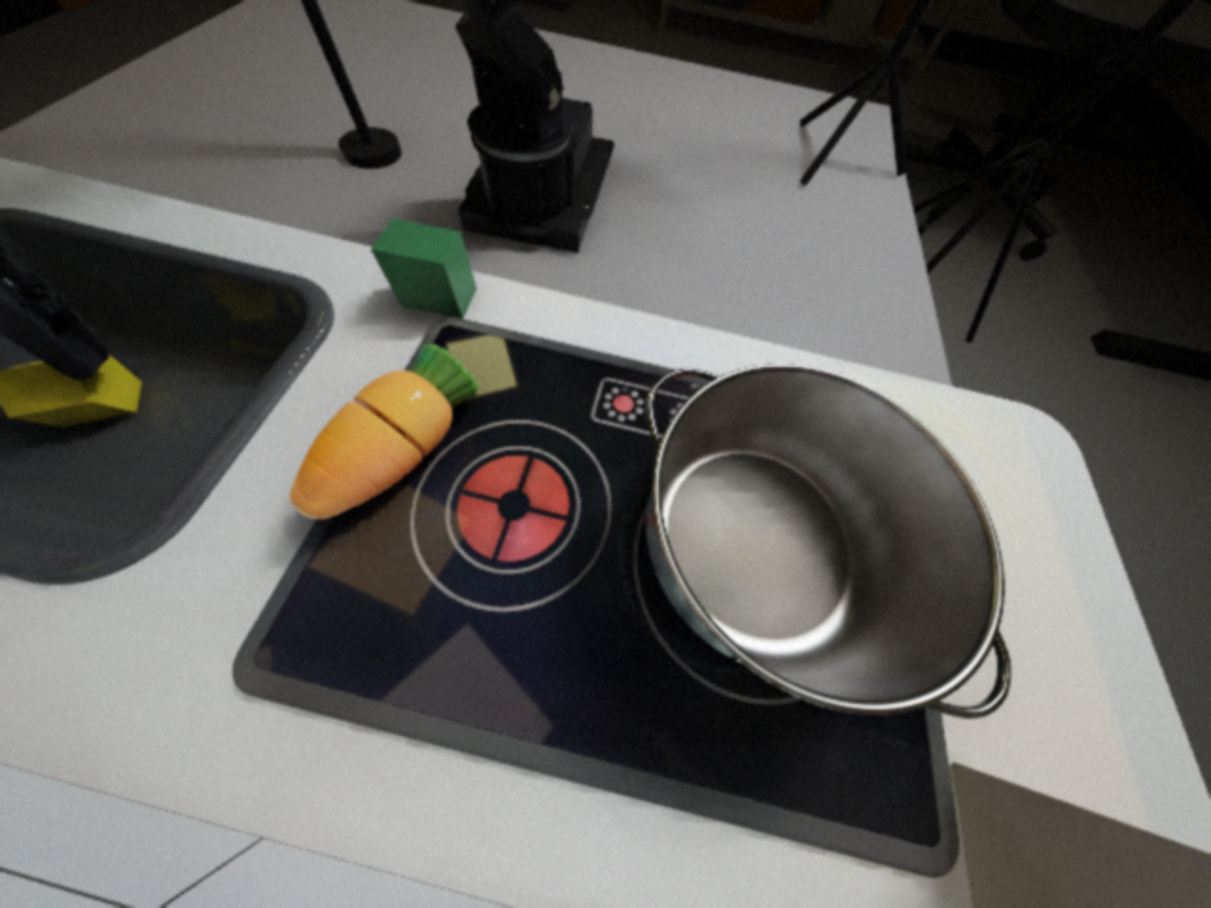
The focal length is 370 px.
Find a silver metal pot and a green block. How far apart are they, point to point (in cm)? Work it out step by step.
Silver metal pot: at (822, 492), depth ≈ 18.6 cm
Green block: at (421, 261), depth ≈ 18.9 cm
Offset in the image plane ≈ 23.6 cm
Depth offset = 18.9 - 18.6 = 0.3 cm
Straight-line distance = √(offset in the image plane² + depth offset²) = √(23.6² + 0.3²) = 23.6 cm
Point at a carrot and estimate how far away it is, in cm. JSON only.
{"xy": [386, 428], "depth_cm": 14.6}
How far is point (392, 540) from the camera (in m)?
0.161
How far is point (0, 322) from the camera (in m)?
0.179
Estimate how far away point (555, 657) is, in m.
0.147
